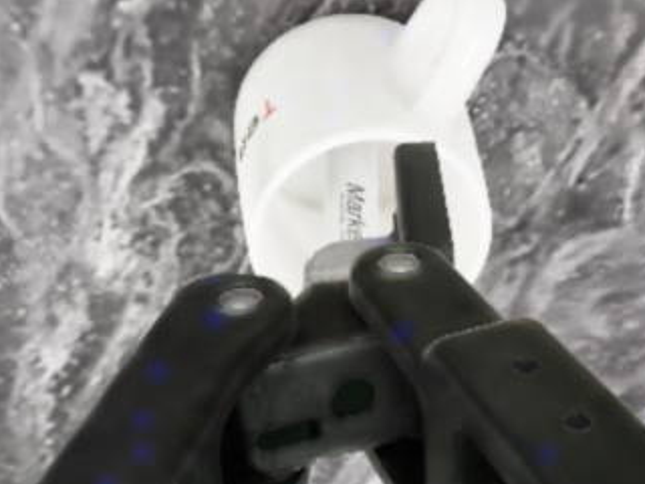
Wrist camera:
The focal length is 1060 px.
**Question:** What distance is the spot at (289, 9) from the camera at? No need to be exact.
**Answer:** 44 centimetres.

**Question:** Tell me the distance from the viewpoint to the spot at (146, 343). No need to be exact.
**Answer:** The depth is 11 centimetres.

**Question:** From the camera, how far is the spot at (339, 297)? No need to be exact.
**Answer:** 13 centimetres.

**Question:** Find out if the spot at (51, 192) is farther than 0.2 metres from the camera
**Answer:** yes

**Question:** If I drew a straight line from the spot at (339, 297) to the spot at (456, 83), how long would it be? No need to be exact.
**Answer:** Approximately 25 centimetres.

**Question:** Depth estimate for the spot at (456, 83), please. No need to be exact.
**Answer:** About 37 centimetres.

